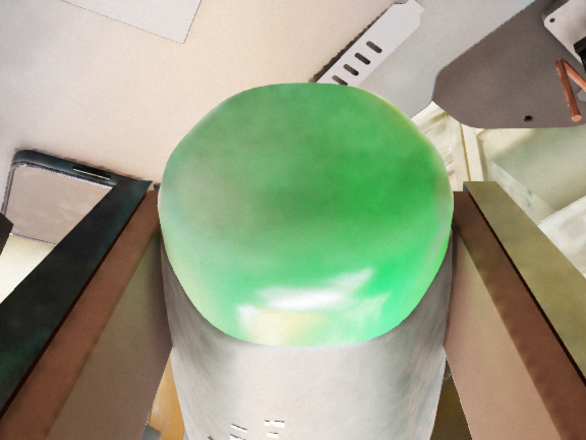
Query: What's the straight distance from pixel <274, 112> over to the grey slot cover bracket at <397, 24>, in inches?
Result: Best guess: 12.2 in.
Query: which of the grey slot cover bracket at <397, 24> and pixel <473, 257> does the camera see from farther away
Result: The grey slot cover bracket at <397, 24> is further away.
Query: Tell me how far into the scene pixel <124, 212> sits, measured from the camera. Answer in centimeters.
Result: 7.4 cm from the camera.
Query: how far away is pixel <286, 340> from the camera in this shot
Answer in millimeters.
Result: It's 61 mm away.
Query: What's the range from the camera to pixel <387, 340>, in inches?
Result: Depth: 2.5 in.
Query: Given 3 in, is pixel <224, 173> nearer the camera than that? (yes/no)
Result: Yes
